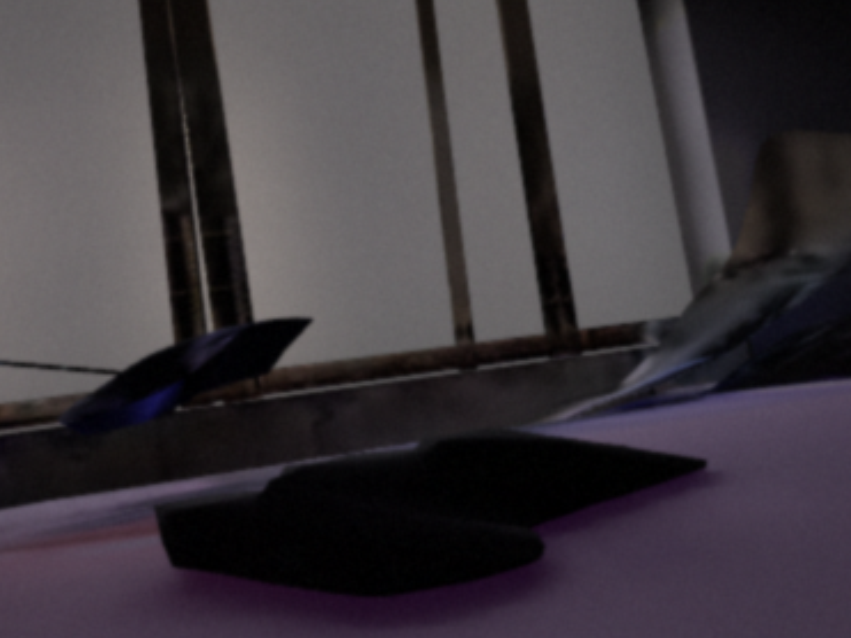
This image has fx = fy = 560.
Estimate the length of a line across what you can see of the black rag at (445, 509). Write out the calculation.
Real span ≈ 16.3 cm
Edges: (175, 566), (694, 457)
Apparent span = √((694 - 175)² + (566 - 457)²) = 530 px
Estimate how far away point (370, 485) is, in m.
0.152
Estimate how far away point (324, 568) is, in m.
0.111
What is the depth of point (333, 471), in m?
0.159
